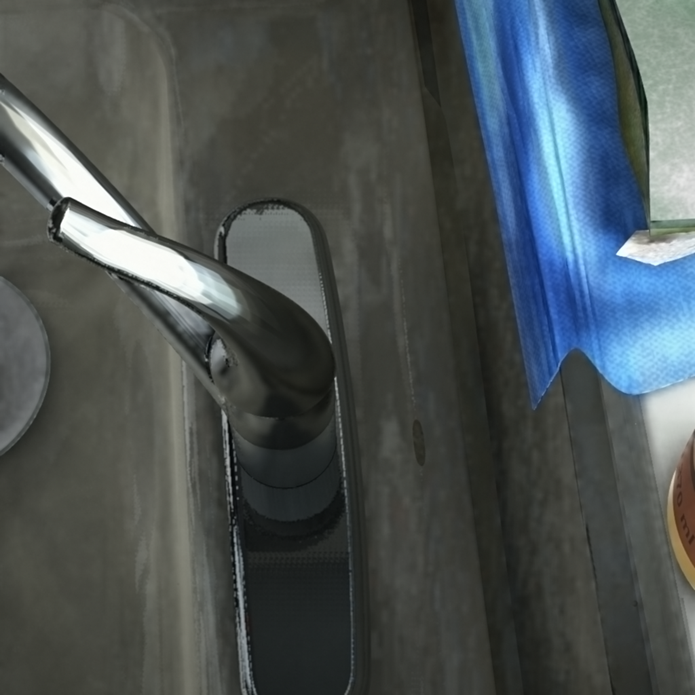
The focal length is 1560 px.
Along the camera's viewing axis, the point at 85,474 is 895 mm out.
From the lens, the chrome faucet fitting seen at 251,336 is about 567 mm away.
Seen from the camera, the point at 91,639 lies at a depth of 854 mm.
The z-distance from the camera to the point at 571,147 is 458 mm.
